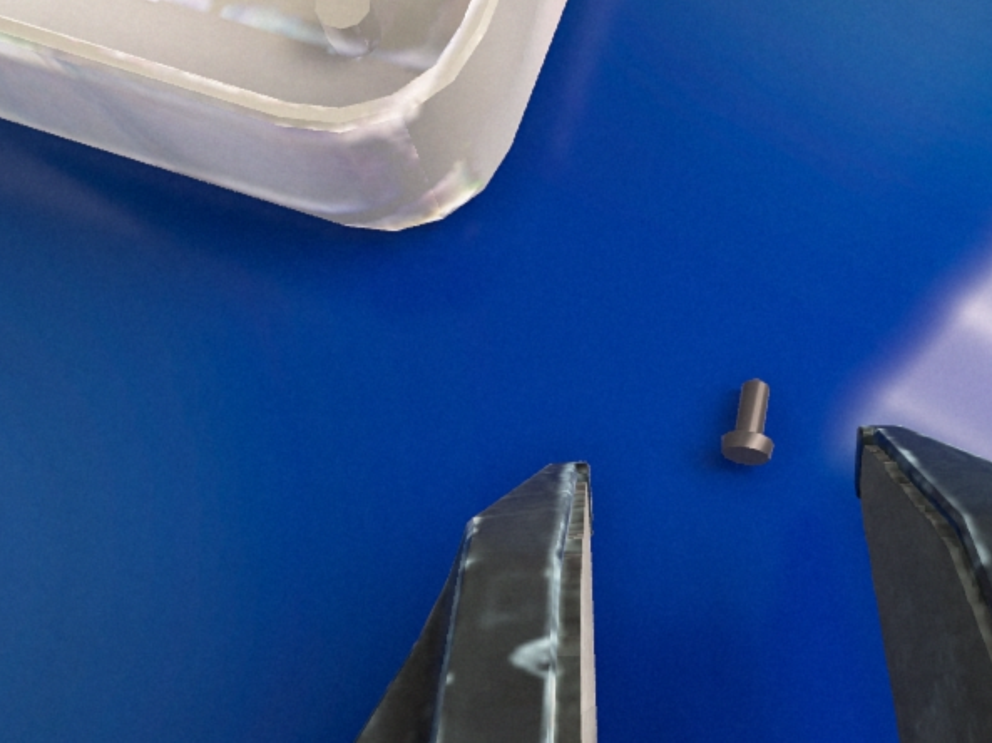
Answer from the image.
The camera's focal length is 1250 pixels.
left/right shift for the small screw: Right by 0.006 m.
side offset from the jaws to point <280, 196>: Left by 0.043 m.
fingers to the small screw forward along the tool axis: 0.012 m.
